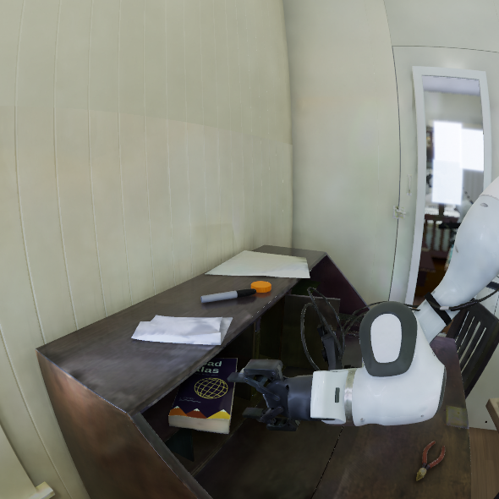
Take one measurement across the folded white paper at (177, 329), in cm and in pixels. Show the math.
Actual size ≈ 17.7 cm
Opposite edges: (136, 329), (227, 331)
Apparent size = √((227 − 136)² + (331 − 329)²) = 91 px
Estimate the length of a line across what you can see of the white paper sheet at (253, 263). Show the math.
Actual size ≈ 27.7 cm
Opposite edges: (224, 262), (307, 265)
Apparent size = √((307 − 224)² + (265 − 262)²) = 83 px
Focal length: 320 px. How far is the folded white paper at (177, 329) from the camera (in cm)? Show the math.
Distance from the camera = focal length × actual size ÷ apparent size = 320 × 17.7 ÷ 91 = 62.2 cm
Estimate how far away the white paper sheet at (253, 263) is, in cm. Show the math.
Distance from the camera = focal length × actual size ÷ apparent size = 320 × 27.7 ÷ 83 = 106.8 cm
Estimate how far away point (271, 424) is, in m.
0.504
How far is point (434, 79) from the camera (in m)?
1.048
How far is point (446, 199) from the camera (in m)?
1.173
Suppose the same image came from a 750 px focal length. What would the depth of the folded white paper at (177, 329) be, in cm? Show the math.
Distance from the camera = focal length × actual size ÷ apparent size = 750 × 17.7 ÷ 91 = 145.9 cm
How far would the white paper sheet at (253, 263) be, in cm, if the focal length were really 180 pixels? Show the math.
Distance from the camera = focal length × actual size ÷ apparent size = 180 × 27.7 ÷ 83 = 60.1 cm
